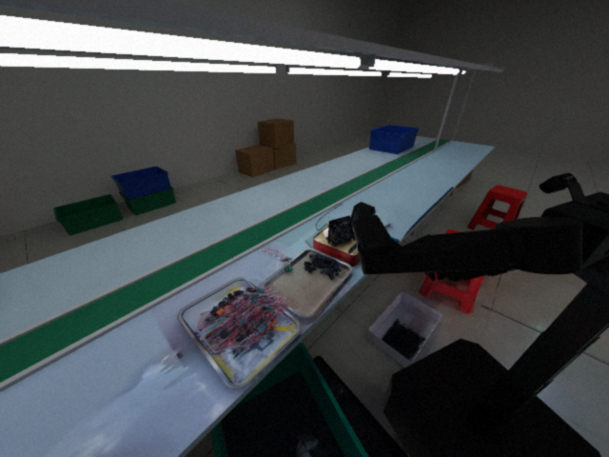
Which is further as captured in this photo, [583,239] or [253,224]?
[253,224]

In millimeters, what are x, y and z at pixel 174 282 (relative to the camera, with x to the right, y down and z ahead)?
(-550, 227, 991)

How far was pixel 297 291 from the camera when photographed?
94.8 centimetres

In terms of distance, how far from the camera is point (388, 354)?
148.6 centimetres

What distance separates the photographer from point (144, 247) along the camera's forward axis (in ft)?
3.962

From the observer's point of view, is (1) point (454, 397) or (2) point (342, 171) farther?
(2) point (342, 171)

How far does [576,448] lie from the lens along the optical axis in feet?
3.017

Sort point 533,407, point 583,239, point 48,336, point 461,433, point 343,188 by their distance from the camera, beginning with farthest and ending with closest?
point 343,188 → point 533,407 → point 461,433 → point 48,336 → point 583,239

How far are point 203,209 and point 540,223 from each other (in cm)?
158.8

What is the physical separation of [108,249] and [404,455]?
1593mm

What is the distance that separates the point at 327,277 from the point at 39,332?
103.2 centimetres

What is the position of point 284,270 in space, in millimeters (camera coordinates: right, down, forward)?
(-87, 188, 1042)

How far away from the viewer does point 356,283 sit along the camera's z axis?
0.994 metres

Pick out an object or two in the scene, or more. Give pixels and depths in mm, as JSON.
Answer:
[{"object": "white plastic box", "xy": [413, 313], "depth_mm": 1752}, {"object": "red tin box", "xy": [343, 257], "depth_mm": 1077}, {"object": "metal tray", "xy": [250, 363], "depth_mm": 694}]

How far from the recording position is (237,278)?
38.85 inches

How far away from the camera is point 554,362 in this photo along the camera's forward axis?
67.4cm

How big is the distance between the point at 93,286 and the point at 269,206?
0.979 m

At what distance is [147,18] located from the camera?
0.392m
